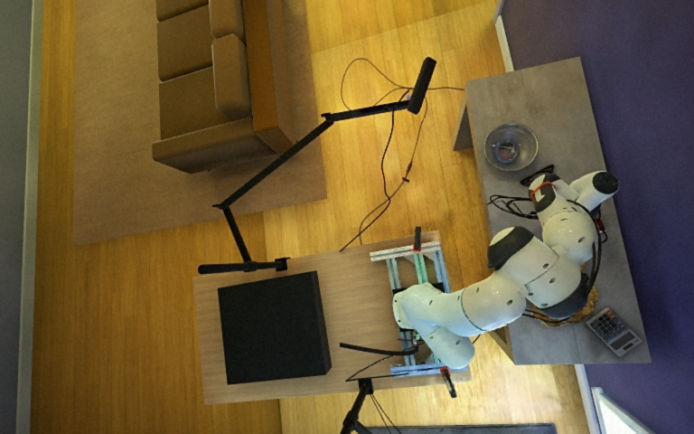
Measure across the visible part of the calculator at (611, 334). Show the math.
True size ≈ 10.4 cm
Edge pixels: (603, 343), (624, 322)
Size in pixels = √((624 − 603)² + (343 − 322)²) = 30 px
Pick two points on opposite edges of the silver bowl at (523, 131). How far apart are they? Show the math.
True size ≈ 19.0 cm
Edge pixels: (511, 122), (511, 170)
Size in pixels = 170 − 122 = 48 px
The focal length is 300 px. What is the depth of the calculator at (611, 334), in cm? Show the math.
Distance from the camera = focal length × true size / size in pixels = 300 × 10.4 / 30 = 104.0 cm
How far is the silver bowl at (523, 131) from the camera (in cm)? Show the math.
Distance from the camera = focal length × true size / size in pixels = 300 × 19.0 / 48 = 118.8 cm
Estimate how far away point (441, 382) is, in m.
1.198
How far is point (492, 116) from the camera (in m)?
1.297
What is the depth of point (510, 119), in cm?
127.7
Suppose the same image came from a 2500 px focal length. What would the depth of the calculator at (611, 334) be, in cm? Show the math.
Distance from the camera = focal length × true size / size in pixels = 2500 × 10.4 / 30 = 866.7 cm
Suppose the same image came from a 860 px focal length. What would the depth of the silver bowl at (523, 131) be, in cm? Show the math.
Distance from the camera = focal length × true size / size in pixels = 860 × 19.0 / 48 = 340.4 cm
